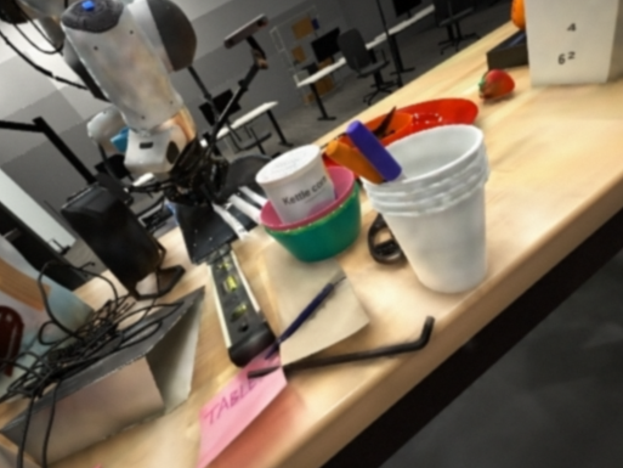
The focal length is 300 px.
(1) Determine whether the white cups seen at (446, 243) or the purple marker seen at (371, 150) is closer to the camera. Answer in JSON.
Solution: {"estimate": "purple marker"}
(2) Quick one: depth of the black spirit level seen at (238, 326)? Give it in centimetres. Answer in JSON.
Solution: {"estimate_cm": 28.7}
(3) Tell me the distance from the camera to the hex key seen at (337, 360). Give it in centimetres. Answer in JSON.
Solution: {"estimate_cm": 22.3}
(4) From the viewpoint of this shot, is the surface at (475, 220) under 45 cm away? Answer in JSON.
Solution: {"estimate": true}
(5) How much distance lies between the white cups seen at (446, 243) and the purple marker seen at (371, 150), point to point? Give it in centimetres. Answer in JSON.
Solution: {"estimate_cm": 8.7}
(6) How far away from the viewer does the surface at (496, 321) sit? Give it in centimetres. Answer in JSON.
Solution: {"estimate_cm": 26.6}
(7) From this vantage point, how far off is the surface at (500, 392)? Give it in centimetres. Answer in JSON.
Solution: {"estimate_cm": 104.2}
